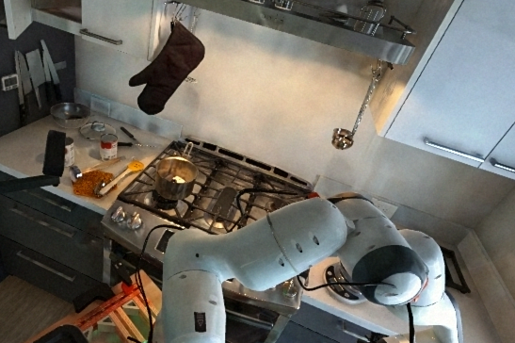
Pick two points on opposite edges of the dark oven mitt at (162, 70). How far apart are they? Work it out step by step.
True size: about 35.2 cm
Edge pixels: (137, 102), (192, 33)
Size in pixels = sqrt((192 - 137)^2 + (102 - 33)^2) = 88 px
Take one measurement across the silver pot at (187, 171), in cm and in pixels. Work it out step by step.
True size: about 17.7 cm
Edge pixels: (156, 171), (198, 171)
Size in pixels = 198 - 156 = 42 px
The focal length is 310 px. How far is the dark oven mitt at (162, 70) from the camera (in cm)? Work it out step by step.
Distance = focal length * true size / size in pixels = 310 * 35.2 / 88 = 124.0 cm
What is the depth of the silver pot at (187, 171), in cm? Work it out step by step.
Distance = focal length * true size / size in pixels = 310 * 17.7 / 42 = 130.6 cm
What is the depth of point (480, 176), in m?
1.331
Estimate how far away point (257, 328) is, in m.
1.188
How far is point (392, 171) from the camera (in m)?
1.443
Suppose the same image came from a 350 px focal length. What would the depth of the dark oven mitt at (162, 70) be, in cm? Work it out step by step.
Distance = focal length * true size / size in pixels = 350 * 35.2 / 88 = 140.0 cm
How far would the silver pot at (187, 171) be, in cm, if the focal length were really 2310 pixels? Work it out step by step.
Distance = focal length * true size / size in pixels = 2310 * 17.7 / 42 = 973.5 cm
